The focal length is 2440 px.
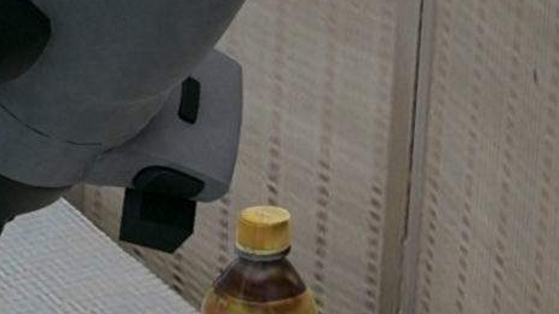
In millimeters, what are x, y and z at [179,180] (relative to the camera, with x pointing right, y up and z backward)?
(-42, -10, -1024)

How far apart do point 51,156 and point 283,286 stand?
44.4cm

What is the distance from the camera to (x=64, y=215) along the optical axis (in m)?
1.95

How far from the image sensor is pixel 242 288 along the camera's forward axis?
4.640 ft

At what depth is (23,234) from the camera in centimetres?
190.9

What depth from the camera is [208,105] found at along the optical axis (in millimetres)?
1034

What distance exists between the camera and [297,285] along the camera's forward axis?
142.3 centimetres

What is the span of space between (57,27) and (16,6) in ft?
0.07

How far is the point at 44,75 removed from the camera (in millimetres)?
940

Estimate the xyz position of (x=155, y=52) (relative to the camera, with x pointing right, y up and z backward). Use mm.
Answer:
(-46, 39, -912)

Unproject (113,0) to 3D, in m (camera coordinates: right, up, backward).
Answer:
(-0.061, 0.057, -0.888)

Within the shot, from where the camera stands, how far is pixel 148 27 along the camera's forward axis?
0.90 meters

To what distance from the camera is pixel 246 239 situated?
141.1cm

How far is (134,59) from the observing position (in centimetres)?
91.5
